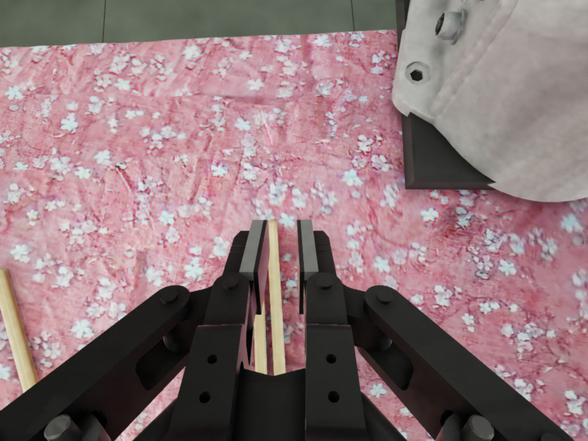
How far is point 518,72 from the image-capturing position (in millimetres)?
140

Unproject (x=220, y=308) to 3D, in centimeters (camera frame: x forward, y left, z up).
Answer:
(9.5, 2.2, -2.7)

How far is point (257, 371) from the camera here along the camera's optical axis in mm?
184

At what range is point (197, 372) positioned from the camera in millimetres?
72

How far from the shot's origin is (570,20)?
116 millimetres

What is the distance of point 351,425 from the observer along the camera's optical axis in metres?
0.063

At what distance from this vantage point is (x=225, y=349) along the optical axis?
0.077 metres

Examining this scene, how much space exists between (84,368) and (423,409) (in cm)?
9.0

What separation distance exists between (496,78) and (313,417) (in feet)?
0.542

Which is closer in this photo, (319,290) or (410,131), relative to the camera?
(319,290)

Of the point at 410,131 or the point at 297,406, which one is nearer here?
the point at 297,406

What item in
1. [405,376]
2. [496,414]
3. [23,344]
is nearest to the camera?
[496,414]

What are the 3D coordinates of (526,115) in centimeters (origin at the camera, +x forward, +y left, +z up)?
(15.1, -11.3, 5.1)

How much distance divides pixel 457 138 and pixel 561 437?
0.162 m

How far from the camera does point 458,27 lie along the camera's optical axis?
0.174 meters

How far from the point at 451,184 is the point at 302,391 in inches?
6.62

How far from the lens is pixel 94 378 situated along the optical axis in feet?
0.250
